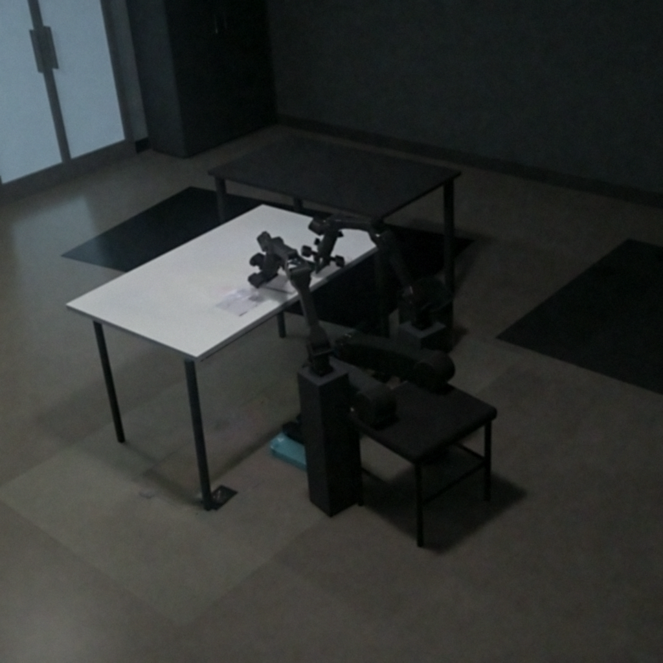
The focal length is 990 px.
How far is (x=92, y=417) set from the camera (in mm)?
4697

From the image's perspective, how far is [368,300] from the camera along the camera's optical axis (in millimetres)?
5526

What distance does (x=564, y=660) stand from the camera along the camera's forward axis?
10.681ft

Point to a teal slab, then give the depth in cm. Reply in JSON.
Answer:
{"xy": [291, 453], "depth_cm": 427.9}

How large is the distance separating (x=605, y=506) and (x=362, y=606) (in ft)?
3.528

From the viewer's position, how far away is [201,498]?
13.507 ft

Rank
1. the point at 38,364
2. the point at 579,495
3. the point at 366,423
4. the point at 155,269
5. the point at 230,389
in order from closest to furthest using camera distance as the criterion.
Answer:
the point at 366,423, the point at 579,495, the point at 155,269, the point at 230,389, the point at 38,364

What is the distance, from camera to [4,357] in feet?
17.264

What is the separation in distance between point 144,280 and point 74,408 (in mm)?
900

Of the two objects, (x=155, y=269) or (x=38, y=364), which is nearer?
(x=155, y=269)

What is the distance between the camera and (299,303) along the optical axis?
5549 mm

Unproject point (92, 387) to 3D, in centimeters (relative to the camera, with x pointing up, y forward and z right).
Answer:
(-27.9, 493.5, -119.0)

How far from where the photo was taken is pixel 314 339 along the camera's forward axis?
365.0cm

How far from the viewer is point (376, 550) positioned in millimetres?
3773

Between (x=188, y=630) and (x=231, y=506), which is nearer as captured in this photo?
(x=188, y=630)

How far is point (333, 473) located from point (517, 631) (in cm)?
92.4

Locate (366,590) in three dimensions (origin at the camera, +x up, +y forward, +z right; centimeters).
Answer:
(-94.0, 359.3, 12.8)

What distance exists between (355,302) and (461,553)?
81.88 inches
